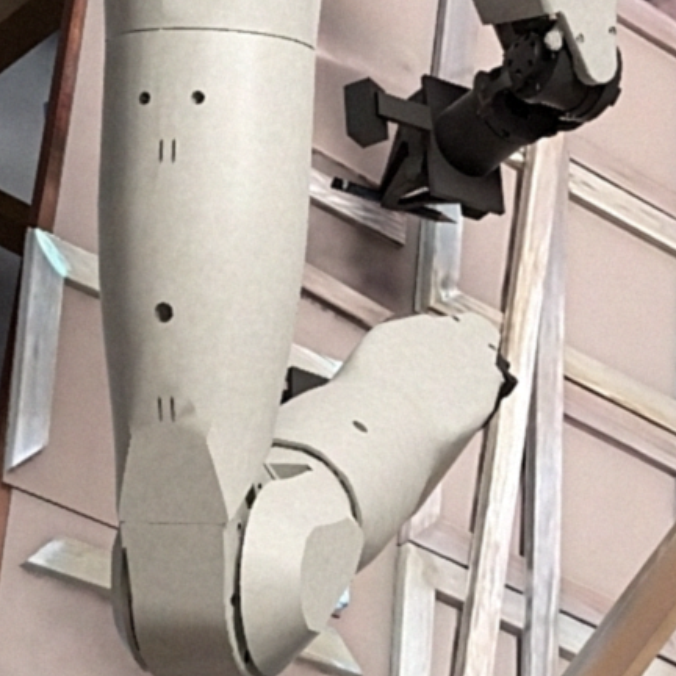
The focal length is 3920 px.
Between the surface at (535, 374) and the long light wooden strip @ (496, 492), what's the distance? Around 0.13 m
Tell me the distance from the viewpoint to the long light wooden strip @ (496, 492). Around 2.99 m
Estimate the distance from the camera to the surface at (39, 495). Around 2.73 m
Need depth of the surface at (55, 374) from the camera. Around 2.79 m
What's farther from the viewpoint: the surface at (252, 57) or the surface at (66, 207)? The surface at (66, 207)
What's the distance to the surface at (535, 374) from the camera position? Around 3.09 m
